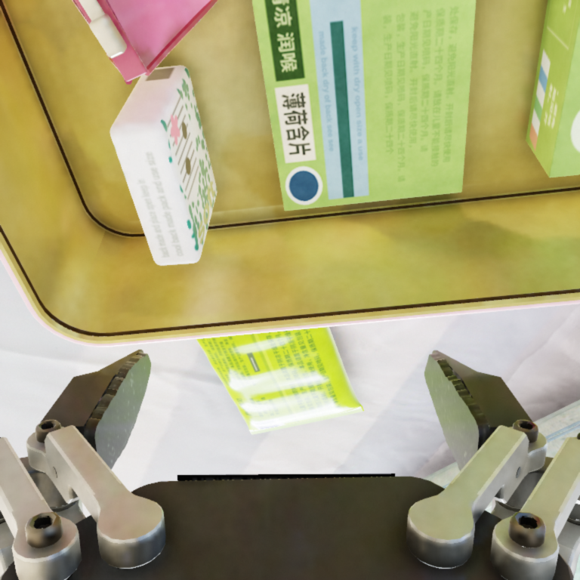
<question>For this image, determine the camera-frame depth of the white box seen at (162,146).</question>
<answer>19.4 centimetres</answer>
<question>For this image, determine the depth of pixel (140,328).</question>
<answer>23.0 centimetres</answer>
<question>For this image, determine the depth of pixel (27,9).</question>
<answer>21.3 centimetres</answer>
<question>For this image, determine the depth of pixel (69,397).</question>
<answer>15.7 centimetres</answer>
